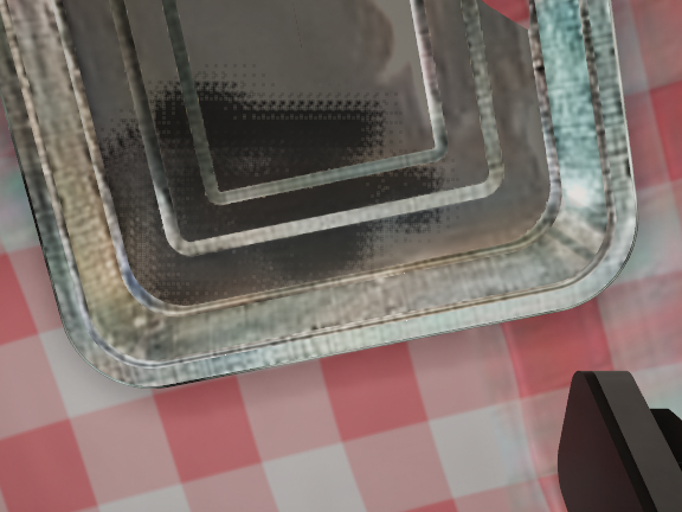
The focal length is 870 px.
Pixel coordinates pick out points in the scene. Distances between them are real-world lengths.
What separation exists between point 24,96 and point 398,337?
0.136 m

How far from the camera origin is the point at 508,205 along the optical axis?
0.283 meters

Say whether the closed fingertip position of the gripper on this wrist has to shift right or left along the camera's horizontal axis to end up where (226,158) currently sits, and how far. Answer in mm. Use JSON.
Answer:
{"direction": "left", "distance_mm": 27}

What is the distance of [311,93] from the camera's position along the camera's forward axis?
0.274 metres

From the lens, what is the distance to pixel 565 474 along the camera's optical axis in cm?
12.9

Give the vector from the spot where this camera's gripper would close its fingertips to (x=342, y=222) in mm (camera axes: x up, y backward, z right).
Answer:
(32, -150, 10)

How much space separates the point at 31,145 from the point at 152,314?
66 millimetres

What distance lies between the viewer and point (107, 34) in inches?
10.57

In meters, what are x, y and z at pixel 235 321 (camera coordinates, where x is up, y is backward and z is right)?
(-0.021, -0.281, -0.034)

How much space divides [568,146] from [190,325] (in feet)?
0.439

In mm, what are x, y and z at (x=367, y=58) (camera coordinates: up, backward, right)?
(62, -272, 8)

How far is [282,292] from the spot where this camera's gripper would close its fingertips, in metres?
0.154

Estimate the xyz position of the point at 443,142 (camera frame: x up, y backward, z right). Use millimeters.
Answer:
(36, -278, 33)

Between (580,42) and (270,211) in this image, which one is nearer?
(580,42)

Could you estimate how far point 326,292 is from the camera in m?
0.284

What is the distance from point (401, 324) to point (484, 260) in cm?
3.6

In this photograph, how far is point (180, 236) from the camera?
281 mm

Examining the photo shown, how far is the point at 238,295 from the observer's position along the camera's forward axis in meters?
0.287

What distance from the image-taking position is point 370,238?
11.18 inches

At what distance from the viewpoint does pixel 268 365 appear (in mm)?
276

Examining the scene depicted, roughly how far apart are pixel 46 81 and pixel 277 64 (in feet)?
0.233

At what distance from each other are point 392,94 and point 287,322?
0.080 meters
